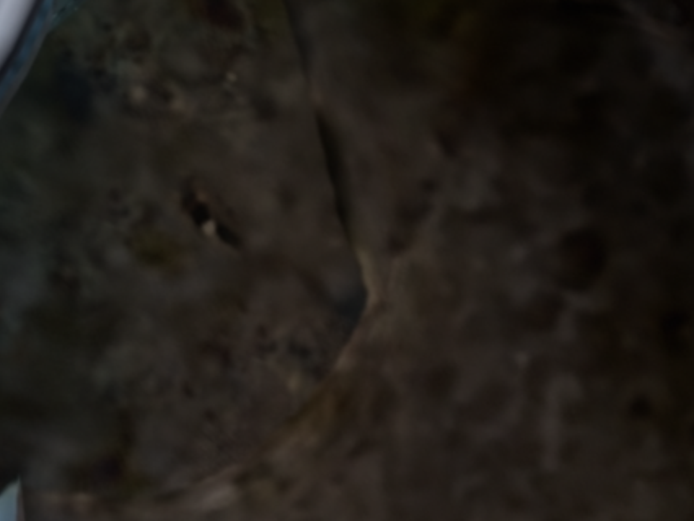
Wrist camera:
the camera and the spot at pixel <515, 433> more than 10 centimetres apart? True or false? true
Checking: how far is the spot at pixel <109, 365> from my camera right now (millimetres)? Close to 262 millimetres.
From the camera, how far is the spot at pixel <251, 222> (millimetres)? The camera is 274 millimetres from the spot at pixel <251, 222>.
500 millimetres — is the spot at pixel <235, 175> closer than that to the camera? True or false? true
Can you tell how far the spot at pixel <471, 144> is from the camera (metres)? I'd estimate 0.293 metres.
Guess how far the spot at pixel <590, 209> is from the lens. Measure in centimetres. I'd estimate 30.4 centimetres.
